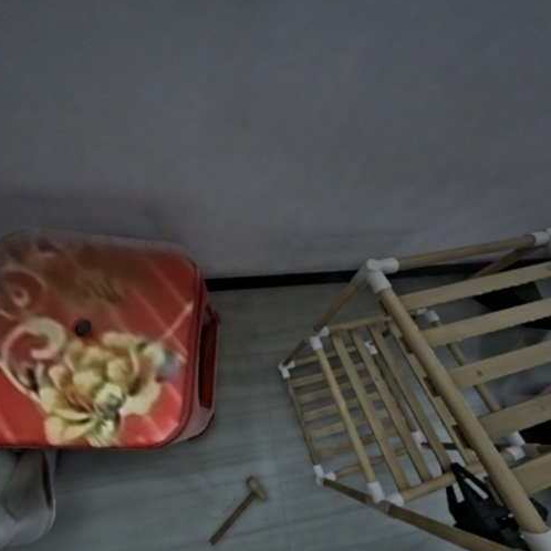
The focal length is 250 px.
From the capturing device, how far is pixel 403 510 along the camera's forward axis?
1.197 feet

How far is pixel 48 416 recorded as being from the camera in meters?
0.232

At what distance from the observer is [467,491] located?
446 millimetres

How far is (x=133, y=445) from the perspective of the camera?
248mm

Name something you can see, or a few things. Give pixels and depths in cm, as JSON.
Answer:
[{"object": "red plastic stool", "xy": [121, 383], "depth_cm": 27.5}]

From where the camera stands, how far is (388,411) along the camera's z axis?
1.735 feet

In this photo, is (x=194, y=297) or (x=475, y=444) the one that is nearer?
(x=475, y=444)

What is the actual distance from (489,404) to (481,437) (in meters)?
0.415

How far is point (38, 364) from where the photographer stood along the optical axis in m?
0.254

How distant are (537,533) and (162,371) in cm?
39.6

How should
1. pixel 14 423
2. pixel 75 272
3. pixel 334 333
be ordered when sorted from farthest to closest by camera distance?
pixel 334 333, pixel 75 272, pixel 14 423

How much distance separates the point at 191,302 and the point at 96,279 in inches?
5.65

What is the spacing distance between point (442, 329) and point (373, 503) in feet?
1.111

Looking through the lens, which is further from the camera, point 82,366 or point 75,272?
point 75,272

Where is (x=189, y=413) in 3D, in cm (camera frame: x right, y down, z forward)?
(-13.4, 21.1, 32.0)

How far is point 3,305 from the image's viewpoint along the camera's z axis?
0.890ft

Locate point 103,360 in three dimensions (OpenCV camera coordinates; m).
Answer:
(-0.238, 0.119, 0.281)

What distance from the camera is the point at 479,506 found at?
42.7cm
